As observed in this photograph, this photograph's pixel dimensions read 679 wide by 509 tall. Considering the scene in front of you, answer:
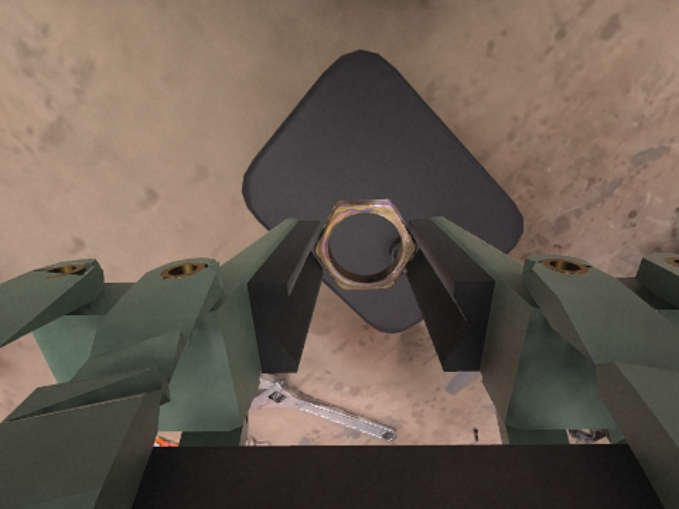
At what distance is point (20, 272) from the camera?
1.788 ft

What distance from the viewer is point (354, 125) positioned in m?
0.210

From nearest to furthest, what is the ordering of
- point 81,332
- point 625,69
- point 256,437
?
point 81,332 < point 625,69 < point 256,437

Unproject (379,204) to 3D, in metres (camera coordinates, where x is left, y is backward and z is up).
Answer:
(-0.014, -0.089, 0.016)

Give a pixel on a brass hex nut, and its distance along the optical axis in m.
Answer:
[393, 217], 0.090 m

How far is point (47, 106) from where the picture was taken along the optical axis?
440 mm

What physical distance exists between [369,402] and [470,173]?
0.545m

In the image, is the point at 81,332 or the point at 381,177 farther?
the point at 381,177

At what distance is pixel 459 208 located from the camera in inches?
8.88

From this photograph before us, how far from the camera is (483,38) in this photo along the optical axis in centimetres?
36.2

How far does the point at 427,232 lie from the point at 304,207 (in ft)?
0.550

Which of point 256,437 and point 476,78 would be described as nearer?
point 476,78

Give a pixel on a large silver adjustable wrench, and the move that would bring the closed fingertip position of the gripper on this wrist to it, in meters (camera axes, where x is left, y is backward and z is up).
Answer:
[277, 395], offset (0.129, -0.479, -0.289)

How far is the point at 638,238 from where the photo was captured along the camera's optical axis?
43.4cm

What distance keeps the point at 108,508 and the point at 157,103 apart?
532mm

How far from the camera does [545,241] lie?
0.449 m

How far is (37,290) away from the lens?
4.1 centimetres

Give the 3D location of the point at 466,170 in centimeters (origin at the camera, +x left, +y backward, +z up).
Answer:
(-10.3, -21.5, 6.7)

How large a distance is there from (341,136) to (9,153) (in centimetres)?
57.4
